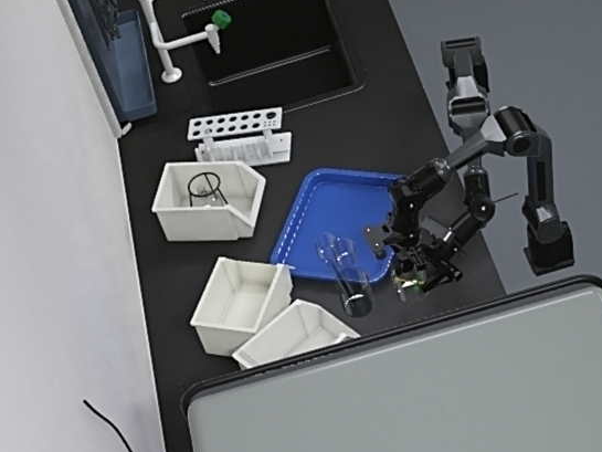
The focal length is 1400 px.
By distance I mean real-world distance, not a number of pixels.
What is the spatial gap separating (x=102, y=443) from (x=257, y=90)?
193.6cm

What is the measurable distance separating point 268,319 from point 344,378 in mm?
778

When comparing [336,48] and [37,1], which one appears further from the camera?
[336,48]

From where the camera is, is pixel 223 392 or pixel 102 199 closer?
pixel 223 392

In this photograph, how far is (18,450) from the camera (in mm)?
1817

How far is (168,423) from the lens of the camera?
304.8 cm

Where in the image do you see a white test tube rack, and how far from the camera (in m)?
(266,145), 3.503 m

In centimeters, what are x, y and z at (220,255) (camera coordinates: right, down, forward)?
(-19.3, 7.1, 335.4)

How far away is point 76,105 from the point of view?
3213 mm

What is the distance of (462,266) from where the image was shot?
317.6 centimetres

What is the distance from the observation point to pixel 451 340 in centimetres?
233.8

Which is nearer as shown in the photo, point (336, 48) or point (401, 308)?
point (401, 308)

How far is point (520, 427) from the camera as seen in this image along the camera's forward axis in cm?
219.8

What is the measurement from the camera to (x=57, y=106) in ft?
9.66

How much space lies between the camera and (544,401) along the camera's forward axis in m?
2.22

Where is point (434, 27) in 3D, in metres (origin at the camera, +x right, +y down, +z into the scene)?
(0.461, -0.688, 4.910)

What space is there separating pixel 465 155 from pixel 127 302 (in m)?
0.82

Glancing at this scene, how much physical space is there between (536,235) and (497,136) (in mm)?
306
